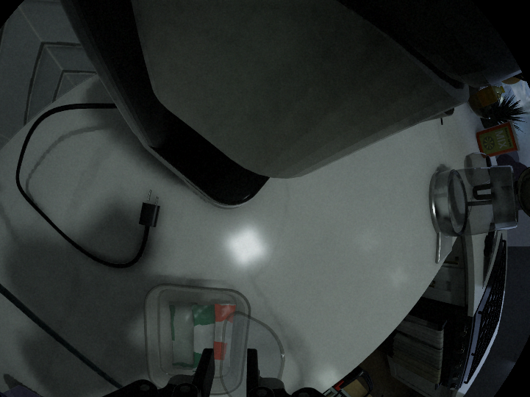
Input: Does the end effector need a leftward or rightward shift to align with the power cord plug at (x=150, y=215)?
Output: left
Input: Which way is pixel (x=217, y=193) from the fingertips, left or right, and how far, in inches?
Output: 0.7in left
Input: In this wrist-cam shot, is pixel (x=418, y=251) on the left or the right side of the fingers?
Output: right
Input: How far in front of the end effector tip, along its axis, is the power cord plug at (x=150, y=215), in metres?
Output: approx. 0.094m
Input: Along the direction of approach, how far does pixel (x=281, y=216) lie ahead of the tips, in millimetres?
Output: approx. 143mm
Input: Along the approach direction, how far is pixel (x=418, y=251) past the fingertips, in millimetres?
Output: approx. 209mm
